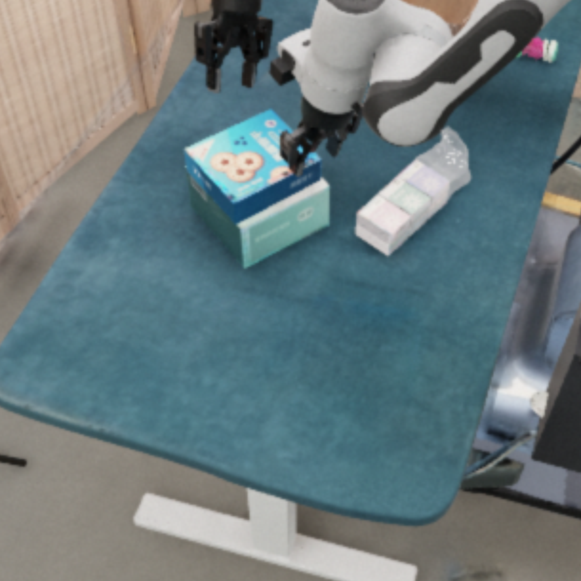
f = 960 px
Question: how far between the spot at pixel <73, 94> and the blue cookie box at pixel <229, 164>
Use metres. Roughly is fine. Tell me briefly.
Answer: ~1.2 m

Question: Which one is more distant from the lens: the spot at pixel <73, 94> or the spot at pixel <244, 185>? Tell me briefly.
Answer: The spot at pixel <73, 94> is further away.

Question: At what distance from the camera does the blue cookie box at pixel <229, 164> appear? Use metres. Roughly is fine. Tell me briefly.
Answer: The blue cookie box at pixel <229, 164> sits about 1.5 m away.

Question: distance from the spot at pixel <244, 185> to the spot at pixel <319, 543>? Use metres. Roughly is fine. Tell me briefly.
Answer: Just about 0.9 m.

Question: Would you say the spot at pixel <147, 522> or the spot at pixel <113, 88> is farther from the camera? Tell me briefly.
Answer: The spot at pixel <113, 88> is further away.

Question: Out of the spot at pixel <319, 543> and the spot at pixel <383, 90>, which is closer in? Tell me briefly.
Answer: the spot at pixel <383, 90>

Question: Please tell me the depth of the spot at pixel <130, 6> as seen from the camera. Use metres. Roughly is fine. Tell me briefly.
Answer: Roughly 2.6 m.

